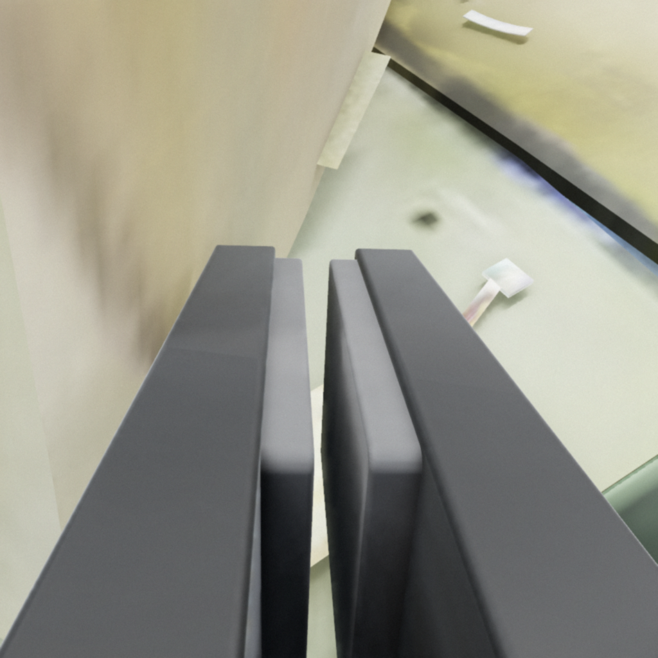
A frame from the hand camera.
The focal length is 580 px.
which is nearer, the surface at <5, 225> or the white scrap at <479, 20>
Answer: surface at <5, 225>
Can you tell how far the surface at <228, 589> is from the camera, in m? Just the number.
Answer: 0.02
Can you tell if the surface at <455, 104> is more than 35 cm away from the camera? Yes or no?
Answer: no
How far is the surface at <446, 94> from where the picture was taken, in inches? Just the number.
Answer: 6
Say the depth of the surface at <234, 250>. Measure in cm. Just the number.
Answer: 6
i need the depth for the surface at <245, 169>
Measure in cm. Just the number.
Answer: 7
